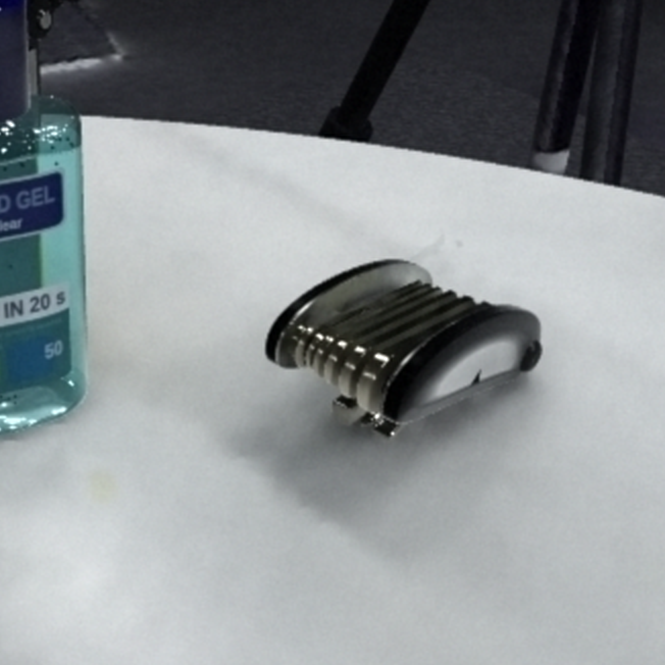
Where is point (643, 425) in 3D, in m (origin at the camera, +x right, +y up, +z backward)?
(0.088, -0.027, -0.359)

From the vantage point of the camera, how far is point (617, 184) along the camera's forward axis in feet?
2.113

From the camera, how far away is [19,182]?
28.9 cm

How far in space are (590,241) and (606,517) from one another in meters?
0.157

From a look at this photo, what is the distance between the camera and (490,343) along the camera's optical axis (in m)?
0.337

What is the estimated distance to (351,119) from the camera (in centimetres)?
83.9

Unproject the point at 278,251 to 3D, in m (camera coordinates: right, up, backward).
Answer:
(-0.019, 0.028, -0.429)

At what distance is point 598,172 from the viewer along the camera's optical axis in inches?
25.23

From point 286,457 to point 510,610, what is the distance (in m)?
0.075

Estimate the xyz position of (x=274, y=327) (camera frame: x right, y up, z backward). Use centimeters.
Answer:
(-1.5, 0.1, -31.9)

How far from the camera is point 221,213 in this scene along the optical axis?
1.479 ft

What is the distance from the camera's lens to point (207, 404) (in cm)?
34.7

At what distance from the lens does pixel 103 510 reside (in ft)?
0.996

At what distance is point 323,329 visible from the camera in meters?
0.323
